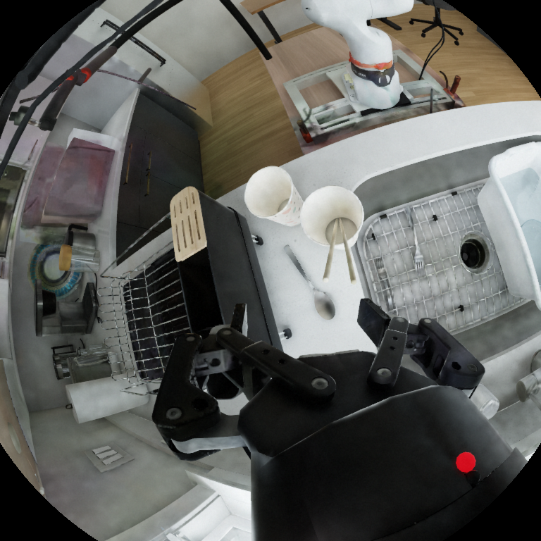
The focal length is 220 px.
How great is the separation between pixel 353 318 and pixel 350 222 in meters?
0.17

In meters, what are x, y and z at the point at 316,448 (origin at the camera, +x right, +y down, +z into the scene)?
(0.009, 0.036, 0.034)

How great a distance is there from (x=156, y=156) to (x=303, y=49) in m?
1.14

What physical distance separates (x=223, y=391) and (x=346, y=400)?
0.825 feet

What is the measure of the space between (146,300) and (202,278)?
0.33 metres

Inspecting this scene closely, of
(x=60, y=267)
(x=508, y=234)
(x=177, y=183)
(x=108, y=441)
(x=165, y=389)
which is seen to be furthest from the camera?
(x=177, y=183)

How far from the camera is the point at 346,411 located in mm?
61

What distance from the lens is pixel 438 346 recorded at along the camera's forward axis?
0.09 meters

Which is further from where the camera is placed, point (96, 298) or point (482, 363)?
point (96, 298)

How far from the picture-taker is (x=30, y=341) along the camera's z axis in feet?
2.17

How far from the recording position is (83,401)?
15.58 inches

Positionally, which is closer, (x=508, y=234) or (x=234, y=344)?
(x=234, y=344)

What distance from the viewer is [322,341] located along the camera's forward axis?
0.38 m

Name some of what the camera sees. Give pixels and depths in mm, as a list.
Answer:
- metal sink grid [408,247]: 503 mm
- silver spoon [326,304]: 381 mm
- dish drying rack [159,330]: 509 mm
- dusty purple rectangle [78,175]: 761 mm
- coffee maker [52,322]: 671 mm
- paper cup [270,196]: 401 mm

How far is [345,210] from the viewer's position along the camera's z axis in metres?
0.34

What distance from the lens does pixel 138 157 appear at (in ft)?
3.61

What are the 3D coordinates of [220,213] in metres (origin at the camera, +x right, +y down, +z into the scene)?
(-0.078, -0.089, 0.328)

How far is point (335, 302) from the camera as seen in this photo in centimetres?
37.7
